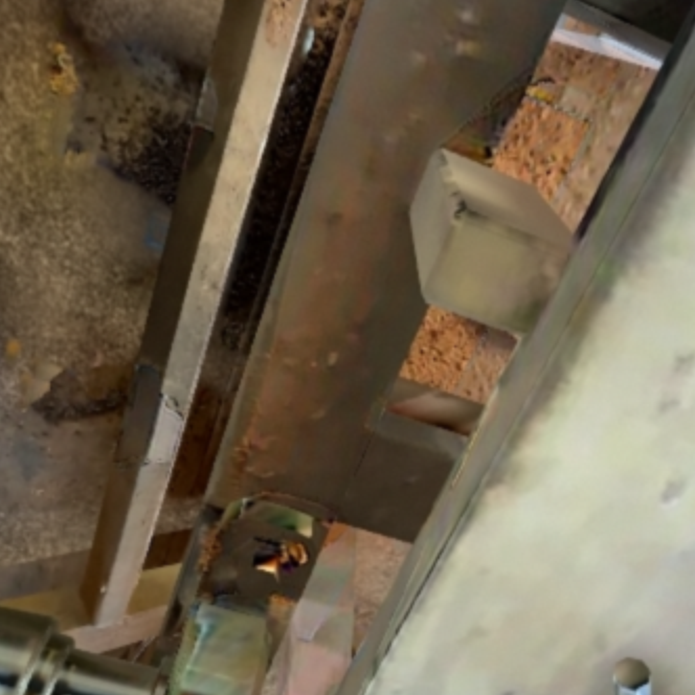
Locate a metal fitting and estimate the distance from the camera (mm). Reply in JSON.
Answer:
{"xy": [19, 681], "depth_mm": 276}

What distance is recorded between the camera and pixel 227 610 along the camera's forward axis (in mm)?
300

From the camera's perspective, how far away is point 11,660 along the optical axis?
0.28m

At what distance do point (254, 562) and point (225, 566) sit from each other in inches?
0.83

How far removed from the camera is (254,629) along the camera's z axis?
0.964 feet

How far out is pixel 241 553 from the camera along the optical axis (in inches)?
11.21

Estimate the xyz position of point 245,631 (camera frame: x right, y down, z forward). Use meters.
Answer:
(-0.042, 0.118, 0.291)

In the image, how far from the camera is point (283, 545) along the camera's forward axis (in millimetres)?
284

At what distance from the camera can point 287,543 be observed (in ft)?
0.93

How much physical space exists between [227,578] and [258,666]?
0.123 feet

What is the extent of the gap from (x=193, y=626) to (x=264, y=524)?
0.171 ft

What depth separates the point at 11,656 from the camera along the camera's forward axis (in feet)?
0.92

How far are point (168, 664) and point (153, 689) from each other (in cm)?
1.4

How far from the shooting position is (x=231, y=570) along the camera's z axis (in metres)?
0.29

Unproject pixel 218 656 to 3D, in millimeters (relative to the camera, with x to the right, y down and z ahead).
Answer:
(-51, 122, 277)
